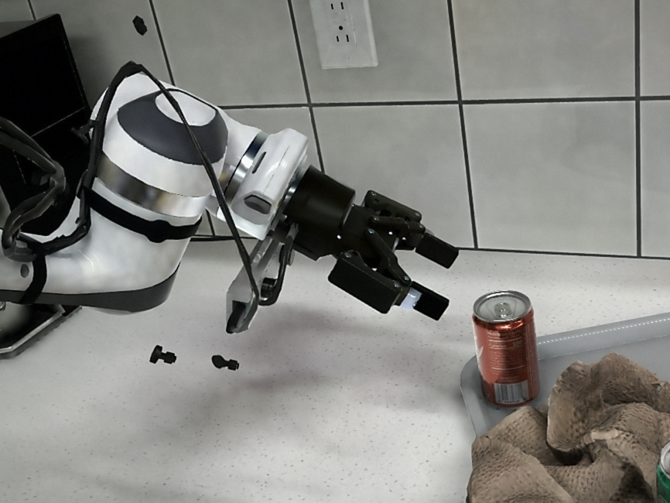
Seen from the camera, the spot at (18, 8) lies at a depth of 122 centimeters.
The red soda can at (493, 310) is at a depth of 79 centimeters.
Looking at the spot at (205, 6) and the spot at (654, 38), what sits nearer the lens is the spot at (654, 38).
